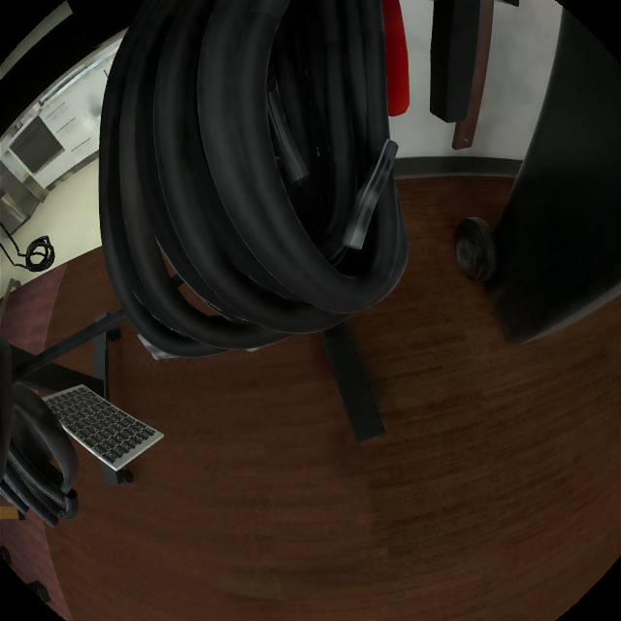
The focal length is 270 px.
From this vantage point, how far off is point (185,467)? Reply in plain English.
Point (185,467) appears at a camera distance of 65.1 cm.

Can you tell me which is farther away, point (126,485) or point (402,50)? Reply in plain English.
Of point (126,485) and point (402,50), the more distant from the viewpoint is point (126,485).

If I drew a straight line from point (441,576) to point (185,467), how long would it be? Reply in plain English.
The real-world distance between point (441,576) and point (185,467) is approximately 80.6 cm.

Which object has the greater depth, point (349,155) or point (441,576)? Reply in plain English.
Measured from the camera, the farther of point (349,155) and point (441,576) is point (441,576).

distance from point (473,460) to point (126,485)? Reply in plain English.
Between point (473,460) and point (126,485), the distance is 106.9 cm.

Could you estimate how far point (366,306) is from the camera? Reply in plain English.
The distance from the camera to point (366,306) comes out to 7.6 cm.

Determine the distance from point (366,306) to point (349,155). Reply in plain English.
Between point (366,306) and point (349,155), the distance is 4.5 cm.

